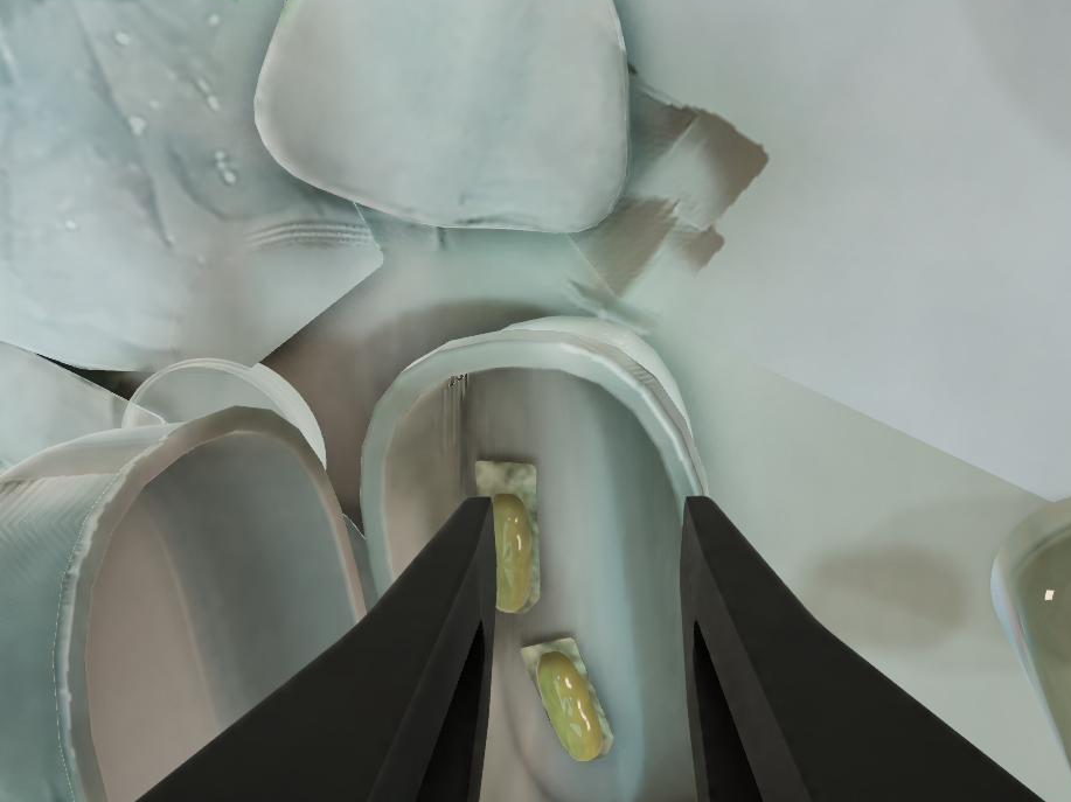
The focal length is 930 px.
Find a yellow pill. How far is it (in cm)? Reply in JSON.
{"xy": [578, 695], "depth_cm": 21.8}
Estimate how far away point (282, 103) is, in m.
0.175
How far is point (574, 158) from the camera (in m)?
0.178
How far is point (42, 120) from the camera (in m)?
0.202
